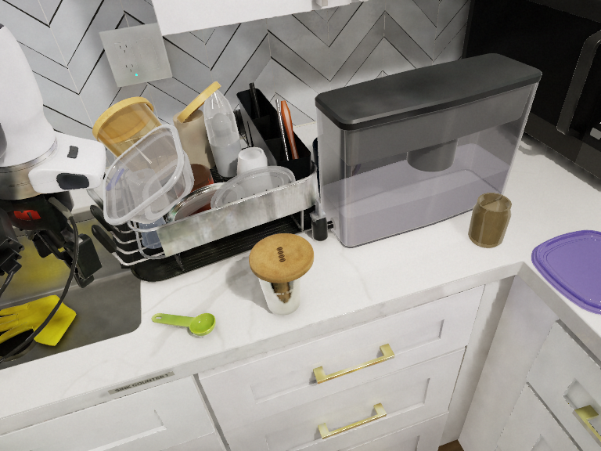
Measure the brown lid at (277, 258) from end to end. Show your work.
Actual size ≈ 9.6 cm
Opposite edges: (248, 258), (313, 258)
Size in pixels = 313 - 248 = 65 px
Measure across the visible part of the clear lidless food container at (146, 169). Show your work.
Actual size ≈ 16.6 cm
Opposite edges: (104, 215), (184, 151)
Size in pixels = √((184 - 104)² + (215 - 151)²) = 102 px
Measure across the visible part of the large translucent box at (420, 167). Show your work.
Actual size ≈ 36.2 cm
Opposite edges: (320, 179), (515, 156)
Size in pixels = √((515 - 320)² + (179 - 156)²) = 196 px
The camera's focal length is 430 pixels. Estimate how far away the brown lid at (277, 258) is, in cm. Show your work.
Depth = focal length × actual size / size in pixels = 430 × 9.6 / 65 = 63.5 cm
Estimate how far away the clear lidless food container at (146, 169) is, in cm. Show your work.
Depth = focal length × actual size / size in pixels = 430 × 16.6 / 102 = 70.0 cm
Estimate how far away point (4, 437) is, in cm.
63.4
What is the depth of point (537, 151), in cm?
98.2
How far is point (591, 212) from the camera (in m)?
0.813
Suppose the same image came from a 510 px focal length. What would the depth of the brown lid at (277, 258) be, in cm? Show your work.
Depth = focal length × actual size / size in pixels = 510 × 9.6 / 65 = 75.3 cm
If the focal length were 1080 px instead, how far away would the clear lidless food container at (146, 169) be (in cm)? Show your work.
Depth = focal length × actual size / size in pixels = 1080 × 16.6 / 102 = 175.8 cm
